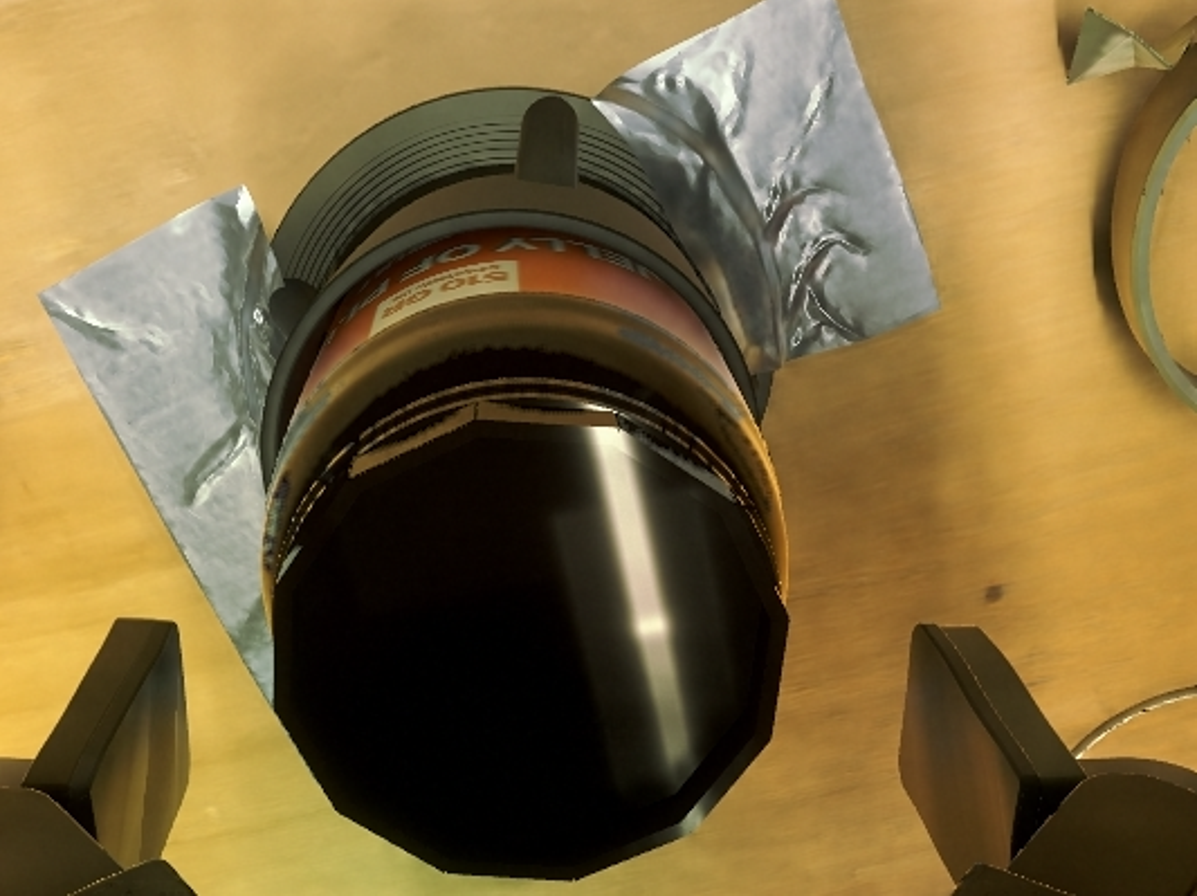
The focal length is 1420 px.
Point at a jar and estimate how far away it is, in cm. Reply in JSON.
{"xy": [486, 582], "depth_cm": 16.5}
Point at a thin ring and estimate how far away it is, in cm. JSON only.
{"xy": [1130, 715], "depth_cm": 31.1}
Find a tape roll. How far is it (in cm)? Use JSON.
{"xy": [1130, 270], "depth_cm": 25.9}
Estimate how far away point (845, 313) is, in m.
0.284
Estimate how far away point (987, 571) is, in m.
0.303
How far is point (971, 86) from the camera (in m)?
0.270
